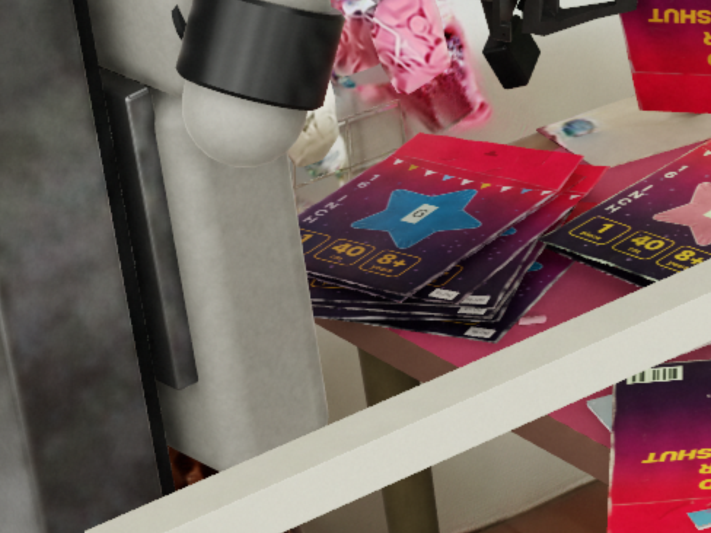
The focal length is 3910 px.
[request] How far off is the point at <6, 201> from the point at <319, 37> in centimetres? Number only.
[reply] 23
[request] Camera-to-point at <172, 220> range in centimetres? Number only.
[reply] 256
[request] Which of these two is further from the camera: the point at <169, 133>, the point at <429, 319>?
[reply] point at <429, 319>
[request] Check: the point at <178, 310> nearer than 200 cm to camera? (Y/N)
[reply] N
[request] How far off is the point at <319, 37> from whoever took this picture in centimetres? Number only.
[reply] 242
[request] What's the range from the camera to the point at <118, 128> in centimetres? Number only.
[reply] 253
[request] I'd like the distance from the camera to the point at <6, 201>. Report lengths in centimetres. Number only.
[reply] 248
